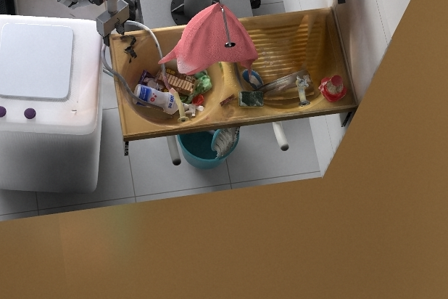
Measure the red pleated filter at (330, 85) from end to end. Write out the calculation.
True size ≈ 10.7 cm
Endpoints: (327, 77), (338, 100)
Size in pixels = √((338 - 327)² + (100 - 77)²) = 25 px
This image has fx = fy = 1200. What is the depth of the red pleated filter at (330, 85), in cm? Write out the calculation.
Depth = focal length × true size / size in pixels = 1200 × 10.7 / 25 = 513.6 cm
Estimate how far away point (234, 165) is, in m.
5.765
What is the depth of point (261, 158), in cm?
578.5
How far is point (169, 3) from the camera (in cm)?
572.4
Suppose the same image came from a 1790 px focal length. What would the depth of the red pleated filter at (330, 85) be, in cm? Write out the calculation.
Depth = focal length × true size / size in pixels = 1790 × 10.7 / 25 = 766.1 cm
